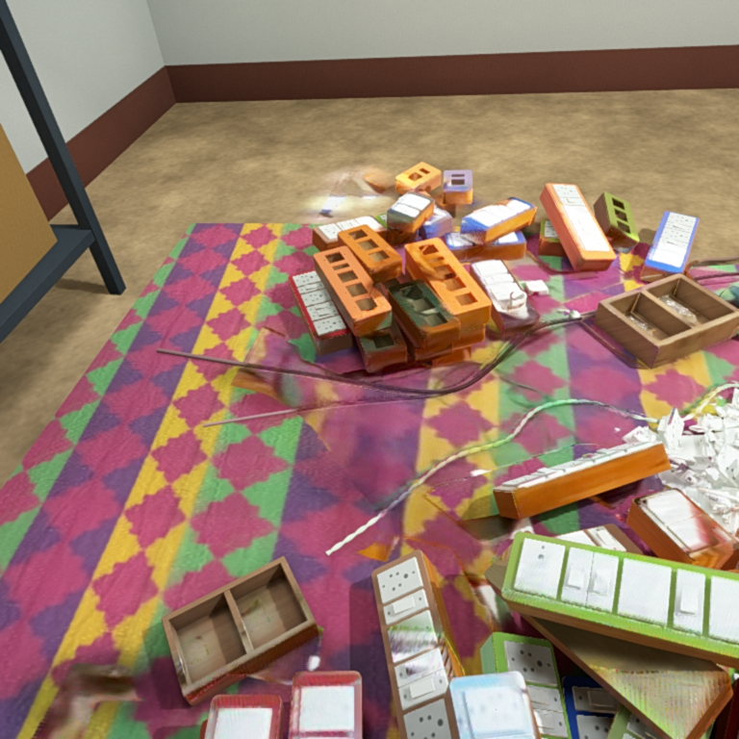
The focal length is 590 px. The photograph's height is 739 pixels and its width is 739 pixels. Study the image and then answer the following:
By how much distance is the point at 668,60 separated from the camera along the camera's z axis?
2.045m

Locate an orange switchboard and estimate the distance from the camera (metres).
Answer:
(589,236), 1.265 metres

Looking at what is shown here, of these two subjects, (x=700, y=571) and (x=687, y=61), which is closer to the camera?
(x=700, y=571)

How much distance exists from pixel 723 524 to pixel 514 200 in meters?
0.857

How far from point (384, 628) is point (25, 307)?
867 mm

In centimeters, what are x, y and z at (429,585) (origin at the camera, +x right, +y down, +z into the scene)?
(7.3, 26.4, 72.3)

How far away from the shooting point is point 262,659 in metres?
0.721

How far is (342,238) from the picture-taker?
4.132 feet

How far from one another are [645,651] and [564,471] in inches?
11.19

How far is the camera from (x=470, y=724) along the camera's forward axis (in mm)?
549

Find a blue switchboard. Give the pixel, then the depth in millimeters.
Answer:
[678,238], 1293 millimeters

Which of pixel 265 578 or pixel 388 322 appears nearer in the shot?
pixel 265 578

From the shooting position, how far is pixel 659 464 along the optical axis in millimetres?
842

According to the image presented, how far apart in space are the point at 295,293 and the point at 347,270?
149 mm

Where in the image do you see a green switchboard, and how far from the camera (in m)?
[615, 598], 0.579 m

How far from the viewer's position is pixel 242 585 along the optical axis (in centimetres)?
78.4

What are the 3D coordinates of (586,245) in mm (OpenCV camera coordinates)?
(456, -260, 1244)

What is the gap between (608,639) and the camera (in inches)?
23.61

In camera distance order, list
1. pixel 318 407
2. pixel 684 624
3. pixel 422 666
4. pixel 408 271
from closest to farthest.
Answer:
pixel 684 624, pixel 422 666, pixel 318 407, pixel 408 271

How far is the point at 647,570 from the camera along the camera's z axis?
0.581 metres
